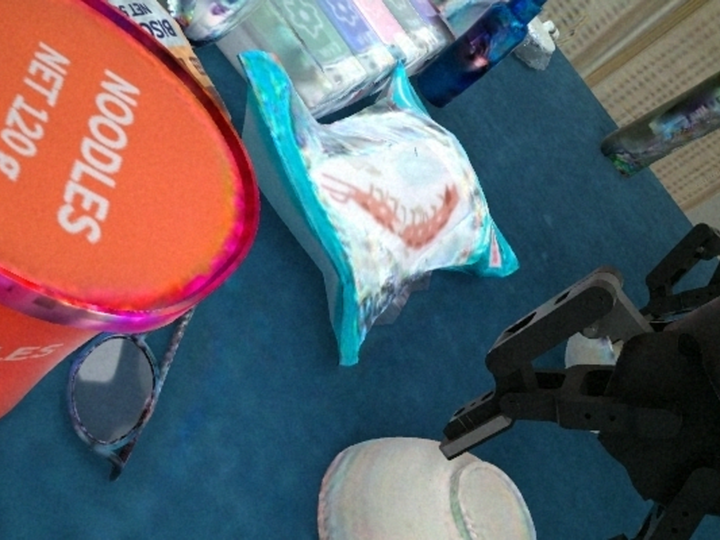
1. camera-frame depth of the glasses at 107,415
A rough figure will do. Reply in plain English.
12in or so.
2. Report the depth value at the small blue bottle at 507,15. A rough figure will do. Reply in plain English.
It's about 26in away.
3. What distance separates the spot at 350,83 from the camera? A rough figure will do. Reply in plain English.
I'd say 21in.
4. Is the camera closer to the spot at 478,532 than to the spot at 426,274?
Yes.
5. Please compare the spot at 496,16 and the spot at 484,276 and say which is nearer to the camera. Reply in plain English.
It looks like the spot at 484,276 is nearer.
